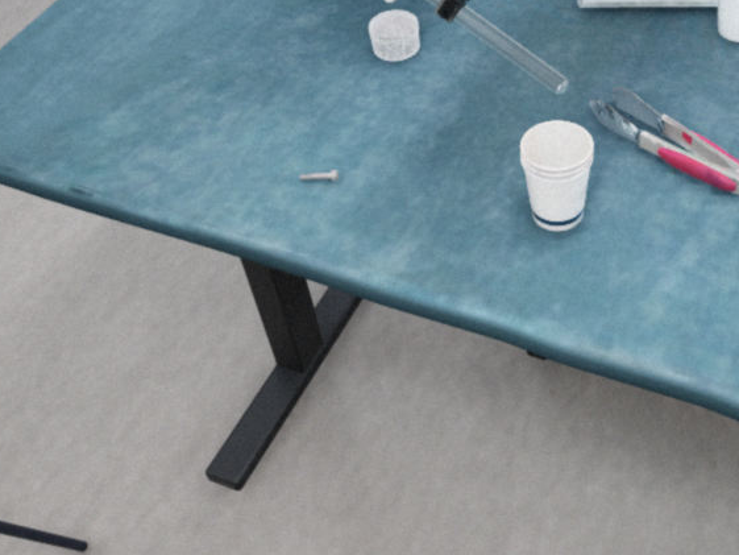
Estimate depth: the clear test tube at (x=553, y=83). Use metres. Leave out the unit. 1.100
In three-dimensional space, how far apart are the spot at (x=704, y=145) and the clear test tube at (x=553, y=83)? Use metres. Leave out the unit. 0.175
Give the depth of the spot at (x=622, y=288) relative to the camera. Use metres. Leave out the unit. 1.008
